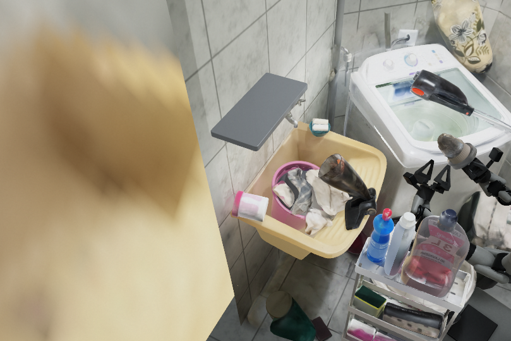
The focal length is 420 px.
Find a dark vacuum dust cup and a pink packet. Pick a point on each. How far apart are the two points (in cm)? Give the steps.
Dark vacuum dust cup: at (360, 200), depth ≈ 158.9 cm
Pink packet: at (381, 338), depth ≈ 173.5 cm
Offset across the image ≈ 59.4 cm
Depth offset = 173.5 - 158.9 = 14.6 cm
Straight-line distance = √(offset across the image² + depth offset²) = √(59.4² + 14.6²) = 61.2 cm
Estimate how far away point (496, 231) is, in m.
1.917
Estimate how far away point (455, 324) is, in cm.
191.4
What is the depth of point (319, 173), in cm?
155.5
